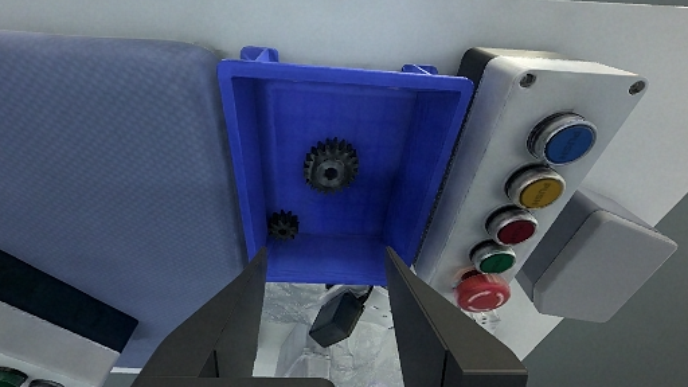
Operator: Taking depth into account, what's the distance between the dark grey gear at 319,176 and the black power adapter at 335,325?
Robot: 16.5 centimeters
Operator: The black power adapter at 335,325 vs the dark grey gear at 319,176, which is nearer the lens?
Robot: The dark grey gear
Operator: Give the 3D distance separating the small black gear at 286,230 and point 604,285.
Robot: 29.8 centimeters
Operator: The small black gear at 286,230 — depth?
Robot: 26.6 centimeters
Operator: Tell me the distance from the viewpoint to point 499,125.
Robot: 16.1 centimeters
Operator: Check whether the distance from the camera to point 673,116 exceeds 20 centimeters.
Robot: Yep
